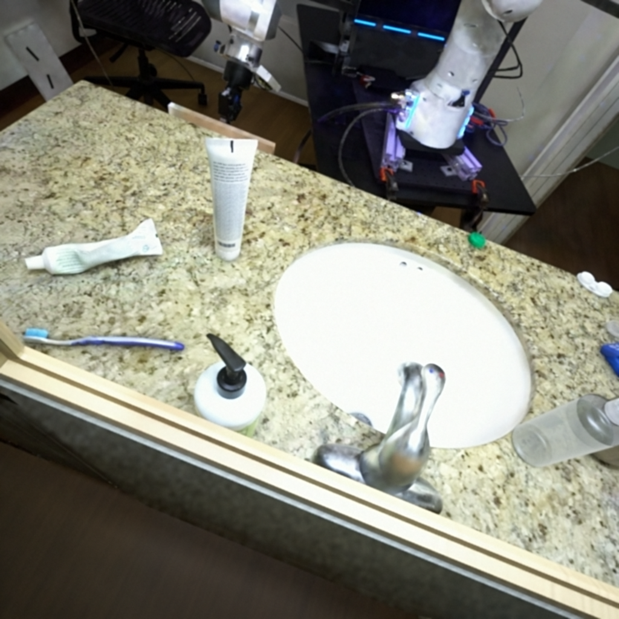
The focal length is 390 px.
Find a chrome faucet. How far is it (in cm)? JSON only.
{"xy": [412, 461], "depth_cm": 38.4}
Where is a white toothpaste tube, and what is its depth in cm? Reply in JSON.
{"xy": [81, 253], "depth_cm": 51.7}
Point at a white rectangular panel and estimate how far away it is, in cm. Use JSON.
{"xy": [27, 53], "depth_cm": 177.4}
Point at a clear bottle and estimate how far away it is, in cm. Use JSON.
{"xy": [554, 440], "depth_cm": 45.6}
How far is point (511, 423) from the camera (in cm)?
60.2
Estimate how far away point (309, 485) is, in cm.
32.4
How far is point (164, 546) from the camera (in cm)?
106.5
